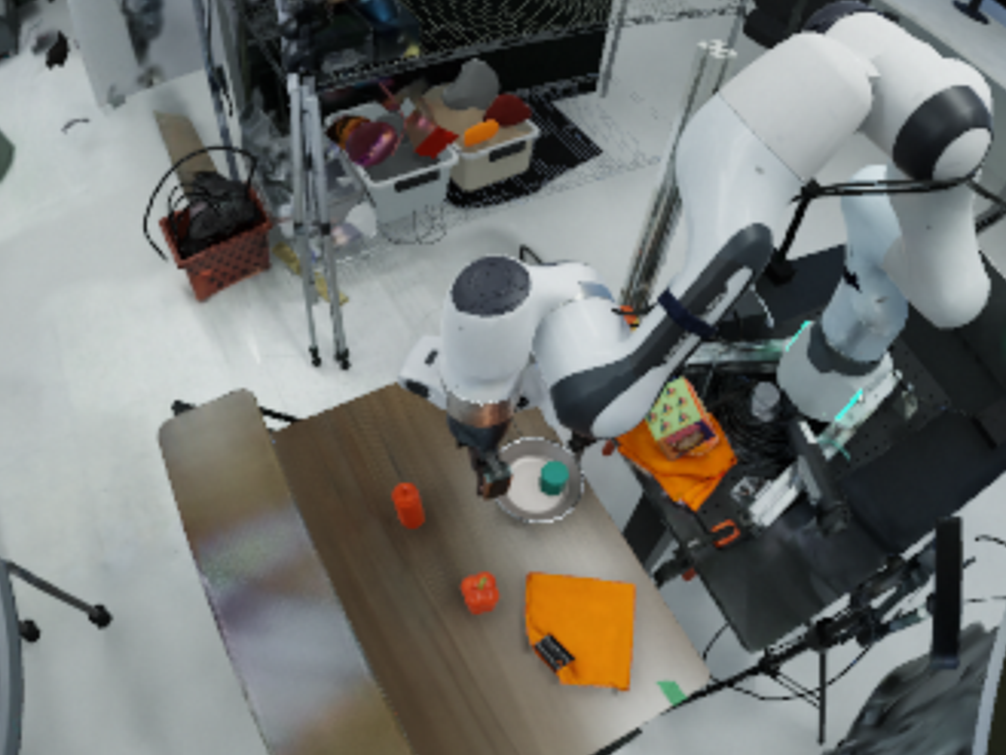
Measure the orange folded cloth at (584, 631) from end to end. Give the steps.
True size ≈ 14.3 cm
Endpoints: (526, 625), (632, 636)
Size in the image = √((632 − 526)² + (636 − 625)²) = 107 px
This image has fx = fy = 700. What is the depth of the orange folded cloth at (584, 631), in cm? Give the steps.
Depth = focal length × true size ÷ size in the image = 700 × 14.3 ÷ 107 = 93.6 cm
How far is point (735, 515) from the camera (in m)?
1.021
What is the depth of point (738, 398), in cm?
107.0
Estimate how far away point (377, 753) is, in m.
0.689
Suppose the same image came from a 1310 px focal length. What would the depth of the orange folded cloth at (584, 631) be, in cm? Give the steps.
Depth = focal length × true size ÷ size in the image = 1310 × 14.3 ÷ 107 = 175.1 cm
